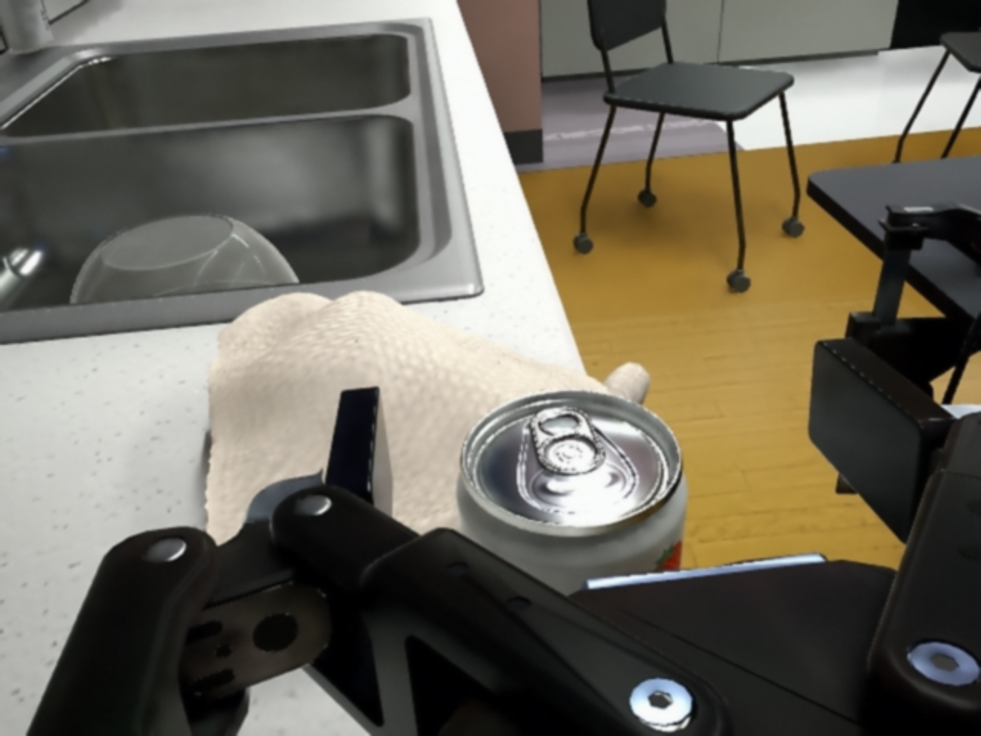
Give the straight-line distance between pixel (29, 379) and the tool tip. Report lengths in meters.
Answer: Around 0.384 meters to pixel (29, 379).
How far forward is pixel (49, 667), measured from the fingertips along where the gripper points? Report lengths in meters.
Answer: Still 0.087 meters.
Is pixel (388, 321) at a distance of less than 0.35 meters from the tips of the gripper fingers?
Answer: yes
Do the fingers need to come up or go down in the wrist cam's view to aim at pixel (49, 667)?
Answer: The answer is down.
need to line the fingers up with pixel (49, 667), which way, left or right?
Answer: Left, no doubt.
